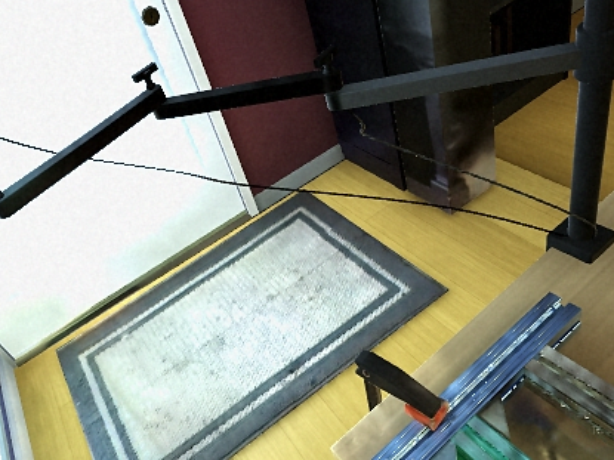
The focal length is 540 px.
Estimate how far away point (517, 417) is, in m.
0.570
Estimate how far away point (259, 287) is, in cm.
188.2
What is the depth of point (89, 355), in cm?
188.3
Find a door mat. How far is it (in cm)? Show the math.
Location: (255, 290)
Edges: (86, 440), (387, 245)
Size in pixels = sqrt((387 - 86)^2 + (440 - 245)^2) = 359 px
Actual size ≈ 114.4 cm
Depth = focal length * actual size / size in pixels = 540 * 114.4 / 359 = 172.1 cm
